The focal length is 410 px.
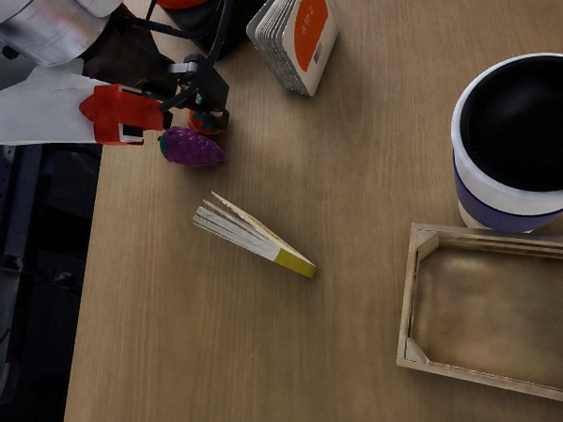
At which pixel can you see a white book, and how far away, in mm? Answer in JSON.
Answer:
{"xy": [303, 18], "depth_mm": 396}

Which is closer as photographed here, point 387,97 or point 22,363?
point 387,97

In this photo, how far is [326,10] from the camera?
0.434 m

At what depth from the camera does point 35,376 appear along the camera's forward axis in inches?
28.52

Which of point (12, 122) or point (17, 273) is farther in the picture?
point (17, 273)

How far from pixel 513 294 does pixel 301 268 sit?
18.0cm

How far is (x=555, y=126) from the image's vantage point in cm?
21.6

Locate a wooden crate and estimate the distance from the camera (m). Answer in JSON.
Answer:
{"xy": [506, 325], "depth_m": 0.325}

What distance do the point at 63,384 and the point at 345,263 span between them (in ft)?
2.082

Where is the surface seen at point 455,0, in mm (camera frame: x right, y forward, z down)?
(188, 431, -227)

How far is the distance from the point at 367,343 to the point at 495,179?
0.209 meters

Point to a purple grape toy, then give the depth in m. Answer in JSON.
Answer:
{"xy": [191, 142], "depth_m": 0.458}

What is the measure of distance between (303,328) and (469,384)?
5.94 inches

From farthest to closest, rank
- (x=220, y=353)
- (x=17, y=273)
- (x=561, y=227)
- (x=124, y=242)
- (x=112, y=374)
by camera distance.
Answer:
(x=17, y=273) → (x=124, y=242) → (x=112, y=374) → (x=220, y=353) → (x=561, y=227)

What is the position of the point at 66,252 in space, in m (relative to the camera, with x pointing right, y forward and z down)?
(-0.428, 0.840, 0.083)

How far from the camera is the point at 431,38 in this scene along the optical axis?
42.8 cm

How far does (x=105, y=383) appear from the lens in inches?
17.87

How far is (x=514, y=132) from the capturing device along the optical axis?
0.223 meters

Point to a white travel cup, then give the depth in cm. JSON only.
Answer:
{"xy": [519, 212], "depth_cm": 23.7}

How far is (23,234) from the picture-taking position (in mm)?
642

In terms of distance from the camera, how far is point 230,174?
0.472m
